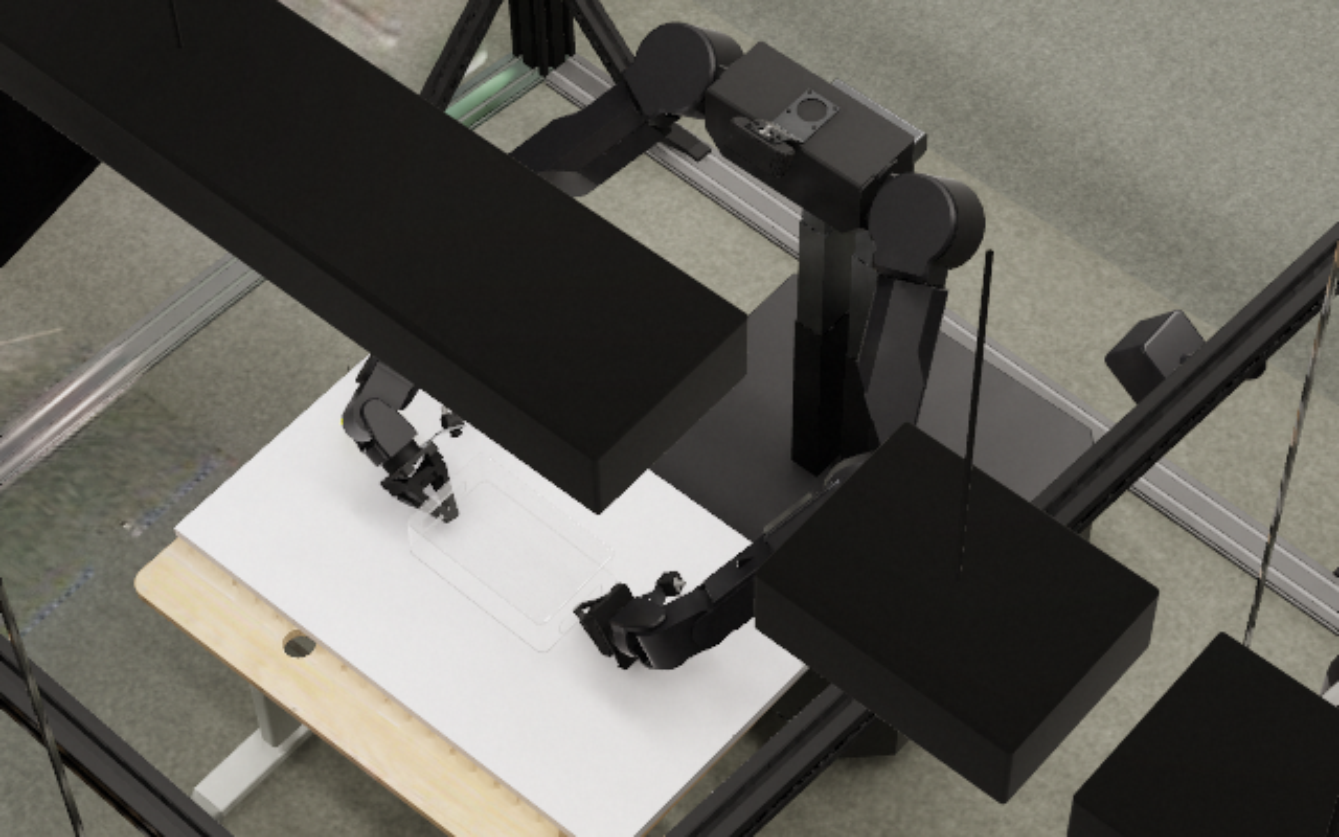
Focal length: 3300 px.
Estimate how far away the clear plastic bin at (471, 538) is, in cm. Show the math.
True span ≈ 25.4 cm
Edges: (435, 493), (579, 604)
Apparent span = √((579 - 435)² + (604 - 493)²) = 182 px
Depth = focal length × true span / apparent span = 3300 × 25.4 / 182 = 460.5 cm
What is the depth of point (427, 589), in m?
4.470
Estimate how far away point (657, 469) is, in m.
5.037
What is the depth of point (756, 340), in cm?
517.9
